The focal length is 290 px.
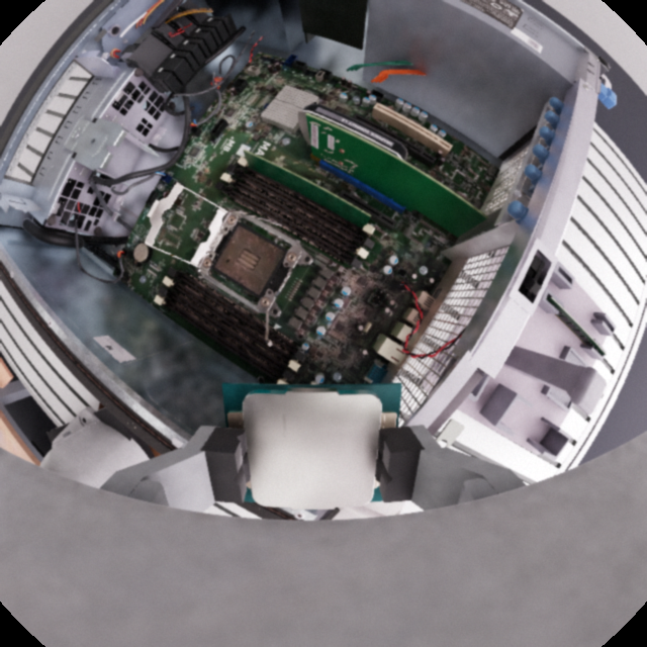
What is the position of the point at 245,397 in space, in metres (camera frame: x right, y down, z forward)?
(-0.023, 0.021, 0.081)

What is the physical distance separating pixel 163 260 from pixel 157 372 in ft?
0.48

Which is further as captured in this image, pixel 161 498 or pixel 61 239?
pixel 61 239

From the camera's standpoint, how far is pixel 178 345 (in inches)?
9.57

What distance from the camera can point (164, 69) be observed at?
18.9cm

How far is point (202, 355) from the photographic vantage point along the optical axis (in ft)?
0.82

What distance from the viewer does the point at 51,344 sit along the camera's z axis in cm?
12.8

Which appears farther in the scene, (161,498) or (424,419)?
(424,419)

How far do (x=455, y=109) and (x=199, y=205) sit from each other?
0.920ft

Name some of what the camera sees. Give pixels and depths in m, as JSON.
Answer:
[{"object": "cpu", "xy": [325, 427], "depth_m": 0.081}, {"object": "green memory module", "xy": [570, 326], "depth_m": 0.262}]

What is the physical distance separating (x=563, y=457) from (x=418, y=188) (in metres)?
0.41

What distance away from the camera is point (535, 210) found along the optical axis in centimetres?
11.6

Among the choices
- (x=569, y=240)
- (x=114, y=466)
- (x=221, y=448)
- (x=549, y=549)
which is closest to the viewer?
(x=549, y=549)

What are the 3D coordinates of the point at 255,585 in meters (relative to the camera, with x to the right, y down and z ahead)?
(-0.008, 0.029, 0.023)

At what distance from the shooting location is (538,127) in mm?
141

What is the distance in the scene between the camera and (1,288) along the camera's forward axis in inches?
12.52

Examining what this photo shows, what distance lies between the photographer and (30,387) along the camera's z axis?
0.33m

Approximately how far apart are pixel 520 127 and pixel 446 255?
0.499 ft
